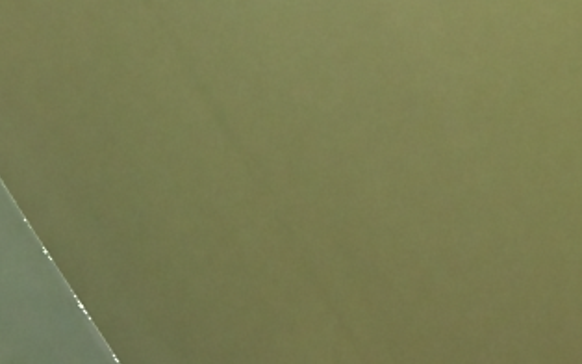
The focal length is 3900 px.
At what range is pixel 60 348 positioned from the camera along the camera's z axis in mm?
732

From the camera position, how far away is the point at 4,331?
0.719 meters

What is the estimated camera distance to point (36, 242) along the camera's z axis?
73.3 centimetres

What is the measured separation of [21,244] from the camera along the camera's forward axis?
0.729 metres

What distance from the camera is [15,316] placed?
723 mm

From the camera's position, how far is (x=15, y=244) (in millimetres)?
727

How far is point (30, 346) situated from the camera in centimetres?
72.5

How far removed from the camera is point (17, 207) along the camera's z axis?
0.730 meters

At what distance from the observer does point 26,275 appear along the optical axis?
72.8 centimetres
